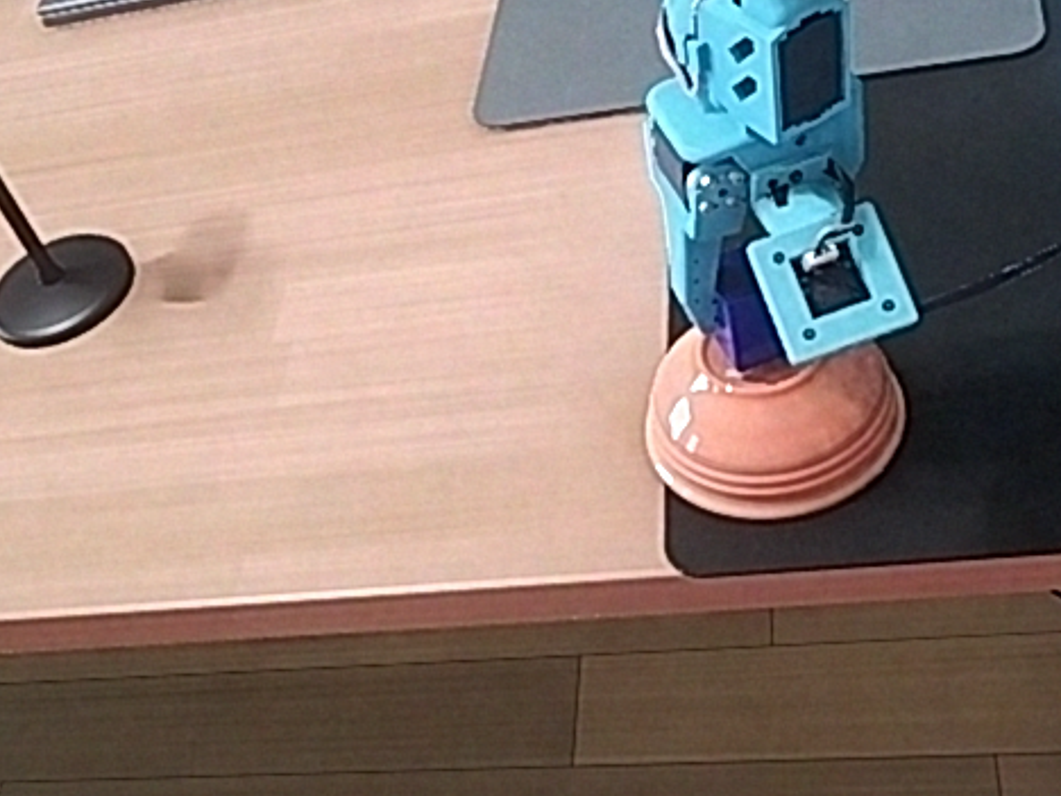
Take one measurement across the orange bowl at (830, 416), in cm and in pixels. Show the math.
Physical size: about 9.9 cm
Edges: (648, 417), (901, 436)
Apparent size = sqrt((901 - 648)^2 + (436 - 417)^2) = 254 px
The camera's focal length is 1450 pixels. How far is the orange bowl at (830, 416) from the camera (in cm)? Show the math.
Distance = focal length * physical size / apparent size = 1450 * 9.9 / 254 = 56.5 cm
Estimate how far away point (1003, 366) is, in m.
0.58
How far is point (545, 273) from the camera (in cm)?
69.3
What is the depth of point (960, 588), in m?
0.55
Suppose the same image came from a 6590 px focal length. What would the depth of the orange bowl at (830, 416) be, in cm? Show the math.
Distance = focal length * physical size / apparent size = 6590 * 9.9 / 254 = 256.9 cm
